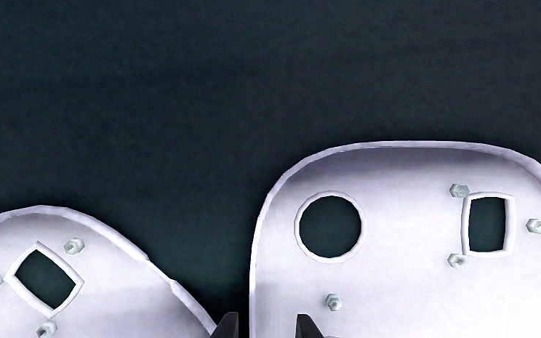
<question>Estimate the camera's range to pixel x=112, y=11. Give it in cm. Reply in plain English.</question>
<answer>From where the picture was taken, pixel x=112, y=11 is about 13 centimetres away.</answer>
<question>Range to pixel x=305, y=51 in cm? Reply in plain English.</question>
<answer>The distance between the lens and pixel x=305, y=51 is 13 centimetres.</answer>
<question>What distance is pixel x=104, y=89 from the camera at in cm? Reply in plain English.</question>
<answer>In this image, the depth of pixel x=104, y=89 is roughly 13 centimetres.</answer>
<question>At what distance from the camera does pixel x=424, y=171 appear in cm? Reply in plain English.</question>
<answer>In this image, the depth of pixel x=424, y=171 is roughly 13 centimetres.</answer>
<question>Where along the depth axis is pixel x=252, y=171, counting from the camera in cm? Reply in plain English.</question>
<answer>Pixel x=252, y=171 sits 13 centimetres from the camera.</answer>
